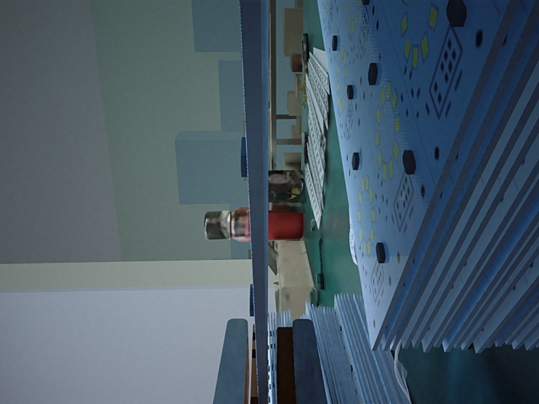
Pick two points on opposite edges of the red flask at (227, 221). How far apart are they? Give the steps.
Actual size ≈ 7.3 cm
Edges: (227, 210), (227, 239)
Apparent size = 239 − 210 = 29 px
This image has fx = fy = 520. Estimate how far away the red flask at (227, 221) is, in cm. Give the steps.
Distance from the camera = focal length × actual size ÷ apparent size = 520 × 7.3 ÷ 29 = 130.9 cm
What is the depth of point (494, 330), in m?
0.130
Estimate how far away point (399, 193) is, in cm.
11.1
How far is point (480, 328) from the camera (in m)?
0.133
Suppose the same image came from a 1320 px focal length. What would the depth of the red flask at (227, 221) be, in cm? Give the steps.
Distance from the camera = focal length × actual size ÷ apparent size = 1320 × 7.3 ÷ 29 = 332.3 cm
